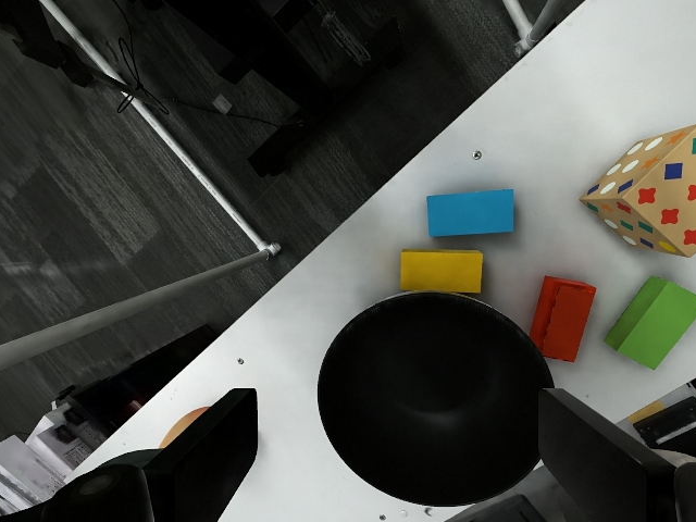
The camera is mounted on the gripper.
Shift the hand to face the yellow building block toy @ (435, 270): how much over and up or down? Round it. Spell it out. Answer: right four centimetres, then up four centimetres
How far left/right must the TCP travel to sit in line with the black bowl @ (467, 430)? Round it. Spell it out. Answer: right seven centimetres
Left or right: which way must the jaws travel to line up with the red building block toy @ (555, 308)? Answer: right
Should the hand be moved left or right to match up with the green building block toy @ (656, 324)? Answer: right
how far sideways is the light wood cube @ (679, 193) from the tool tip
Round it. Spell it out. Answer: right eighteen centimetres
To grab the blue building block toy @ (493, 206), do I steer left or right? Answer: right
